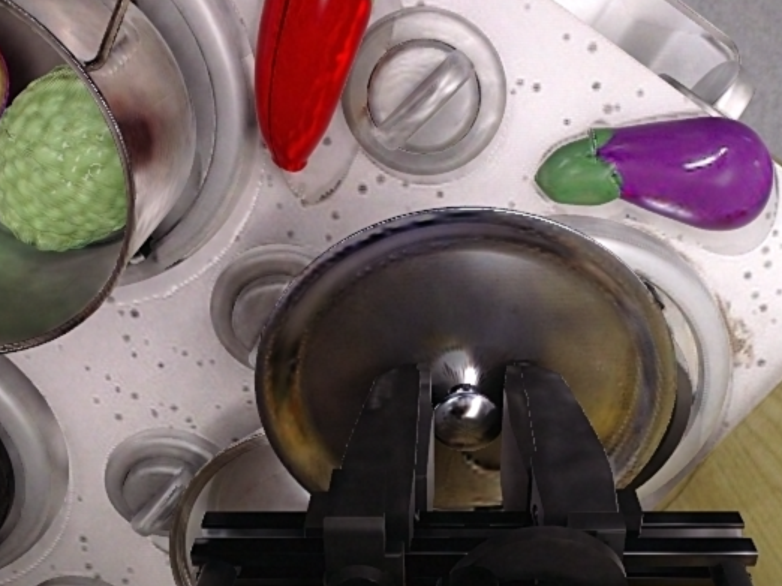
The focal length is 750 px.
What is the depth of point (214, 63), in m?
0.23
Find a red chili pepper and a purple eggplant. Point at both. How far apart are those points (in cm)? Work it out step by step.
Red chili pepper: pixel (262, 98), depth ~ 22.2 cm
Purple eggplant: pixel (694, 162), depth ~ 23.9 cm
Offset across the image ~ 13.4 cm
Depth offset = 23.9 - 22.2 = 1.7 cm
Distance = sqrt(offset across the image**2 + depth offset**2) = sqrt(13.4**2 + 1.7**2) = 13.5 cm
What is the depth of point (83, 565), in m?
0.33
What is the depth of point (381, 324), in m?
0.17
